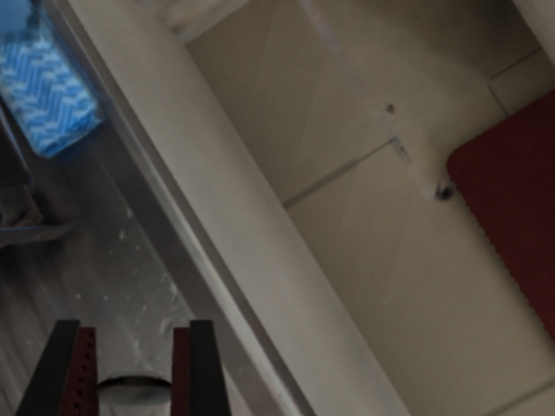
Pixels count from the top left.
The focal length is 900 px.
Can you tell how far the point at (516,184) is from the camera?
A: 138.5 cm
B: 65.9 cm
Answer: A
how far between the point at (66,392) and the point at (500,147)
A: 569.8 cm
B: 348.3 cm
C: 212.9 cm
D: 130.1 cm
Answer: D
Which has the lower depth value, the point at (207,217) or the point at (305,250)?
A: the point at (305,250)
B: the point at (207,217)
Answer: B
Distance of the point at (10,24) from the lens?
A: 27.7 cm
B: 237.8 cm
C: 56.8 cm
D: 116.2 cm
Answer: C
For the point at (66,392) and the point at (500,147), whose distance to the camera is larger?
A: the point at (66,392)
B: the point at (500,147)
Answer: B
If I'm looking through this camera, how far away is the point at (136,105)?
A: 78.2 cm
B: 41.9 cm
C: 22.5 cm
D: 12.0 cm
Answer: A
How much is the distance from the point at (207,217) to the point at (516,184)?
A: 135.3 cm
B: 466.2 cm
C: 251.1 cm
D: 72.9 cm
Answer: D
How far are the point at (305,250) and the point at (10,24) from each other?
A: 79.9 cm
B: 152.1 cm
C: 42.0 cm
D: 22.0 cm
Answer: A
